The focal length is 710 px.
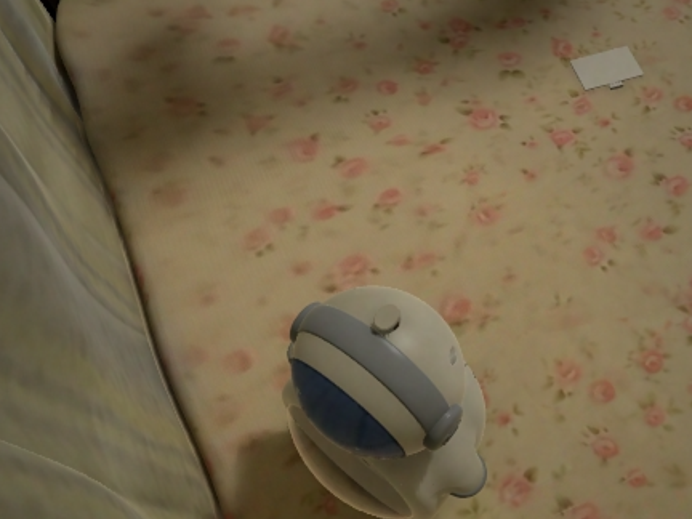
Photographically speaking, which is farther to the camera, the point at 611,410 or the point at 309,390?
the point at 611,410

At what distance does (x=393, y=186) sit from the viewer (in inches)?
23.43

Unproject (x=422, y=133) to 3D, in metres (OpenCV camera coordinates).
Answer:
(0.067, -0.110, 0.615)

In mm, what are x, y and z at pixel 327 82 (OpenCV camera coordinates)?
(-17, -165, 654)

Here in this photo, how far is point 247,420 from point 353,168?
22.5 cm

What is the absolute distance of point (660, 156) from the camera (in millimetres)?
575

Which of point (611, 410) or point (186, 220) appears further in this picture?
point (186, 220)

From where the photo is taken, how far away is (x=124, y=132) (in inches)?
26.02

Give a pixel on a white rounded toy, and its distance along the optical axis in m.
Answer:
(420,412), 0.346 m

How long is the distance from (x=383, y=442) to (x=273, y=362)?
205 millimetres

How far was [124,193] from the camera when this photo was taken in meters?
0.63

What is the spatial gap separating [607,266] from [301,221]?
249mm

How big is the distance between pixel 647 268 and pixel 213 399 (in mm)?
343

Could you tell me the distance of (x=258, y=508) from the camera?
49.7 cm

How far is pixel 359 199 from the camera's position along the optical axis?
0.59 m

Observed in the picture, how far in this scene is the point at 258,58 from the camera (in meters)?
0.68

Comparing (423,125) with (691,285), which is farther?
(423,125)

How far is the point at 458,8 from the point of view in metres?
0.68

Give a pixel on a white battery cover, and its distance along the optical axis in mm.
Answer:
(595, 68), 621 mm
